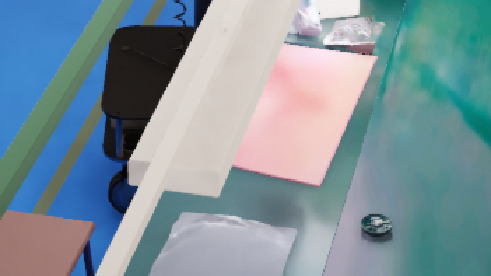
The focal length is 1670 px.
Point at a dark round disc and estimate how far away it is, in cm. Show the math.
Location: (369, 224)
Opposite edges: (360, 226), (391, 226)
Span in pixels = 391 − 360 = 31 px
Physical span ≈ 6.6 cm
Distance from the camera = focal length × physical span ÷ span in pixels = 1670 × 6.6 ÷ 31 = 355.5 cm
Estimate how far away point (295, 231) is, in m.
3.625
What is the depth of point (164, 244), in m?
3.583
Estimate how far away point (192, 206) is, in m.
3.707
